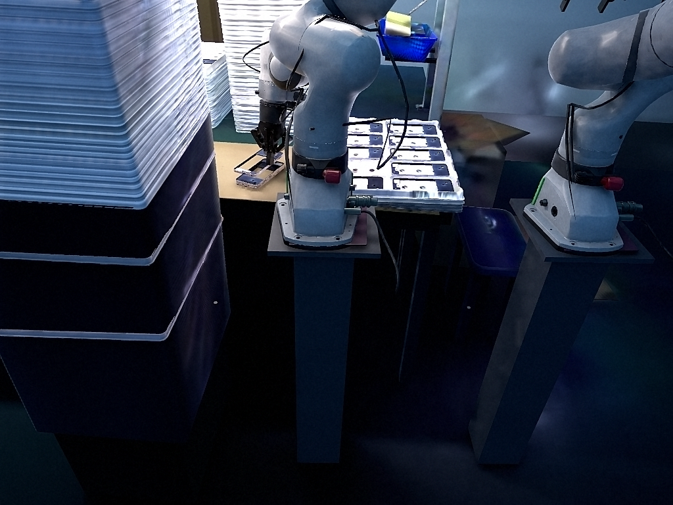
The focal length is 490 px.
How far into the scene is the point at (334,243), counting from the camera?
97.4 cm

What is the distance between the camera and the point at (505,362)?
132.2 cm

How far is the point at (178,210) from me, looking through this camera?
102.7 cm

